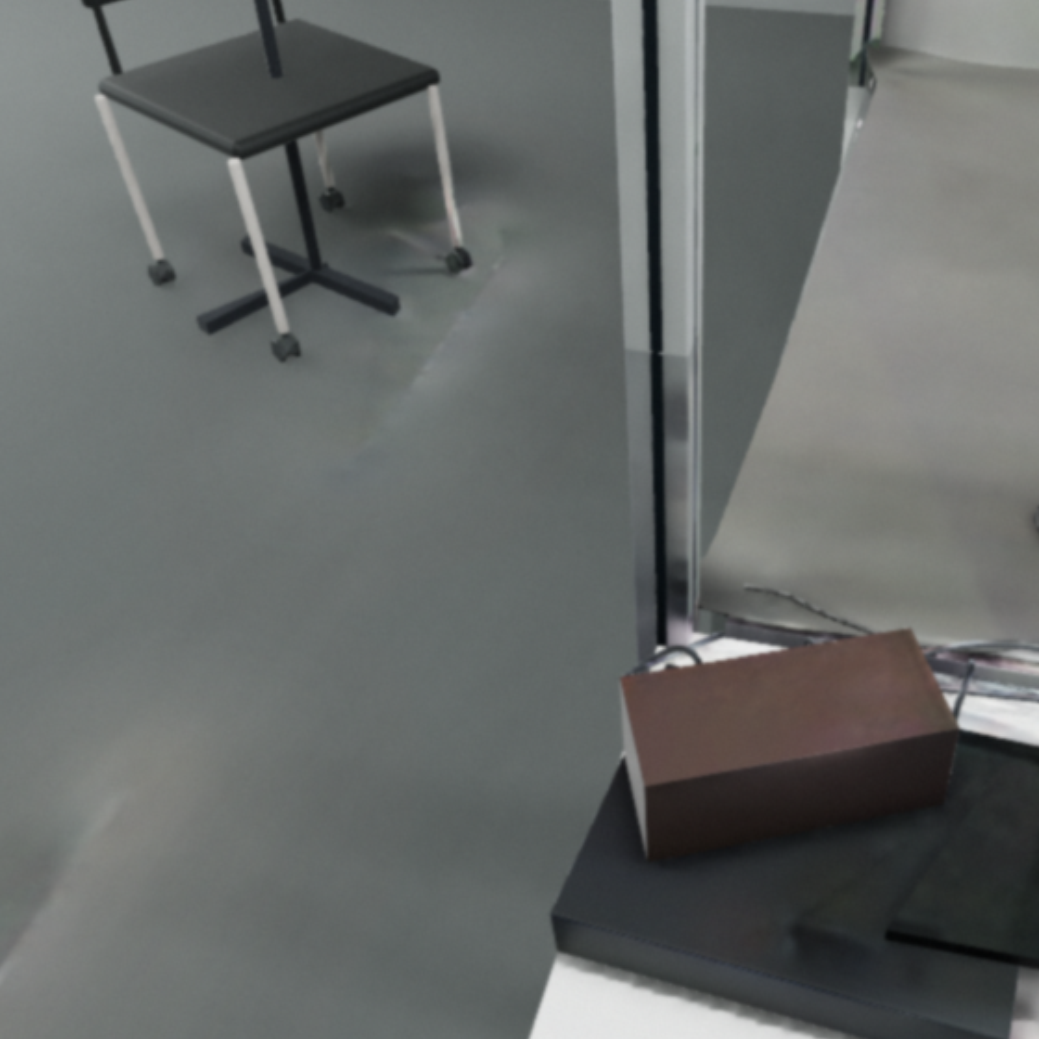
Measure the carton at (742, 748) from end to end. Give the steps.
Actual size: about 19.0 cm
Endpoints: (627, 771), (949, 708)
Size in pixels = sqrt((949 - 627)^2 + (771 - 708)^2) = 328 px
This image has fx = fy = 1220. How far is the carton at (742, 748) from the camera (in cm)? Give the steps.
Depth = focal length * actual size / size in pixels = 1220 * 19.0 / 328 = 70.7 cm
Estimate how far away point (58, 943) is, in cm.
151.6
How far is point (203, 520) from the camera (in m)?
2.136
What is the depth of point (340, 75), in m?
2.480
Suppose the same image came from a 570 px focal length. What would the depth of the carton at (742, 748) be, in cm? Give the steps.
Depth = focal length * actual size / size in pixels = 570 * 19.0 / 328 = 33.0 cm
